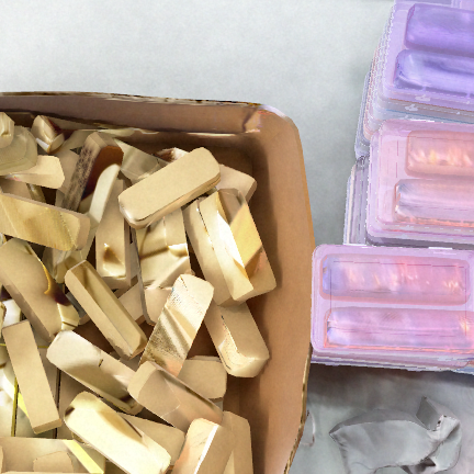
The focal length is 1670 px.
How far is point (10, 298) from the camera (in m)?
1.789
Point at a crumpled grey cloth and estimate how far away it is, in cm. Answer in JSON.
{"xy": [394, 438], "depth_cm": 173.4}
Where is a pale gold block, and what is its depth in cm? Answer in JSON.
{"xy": [162, 199], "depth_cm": 173.7}
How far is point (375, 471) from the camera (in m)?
1.761
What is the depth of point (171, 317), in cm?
170.5
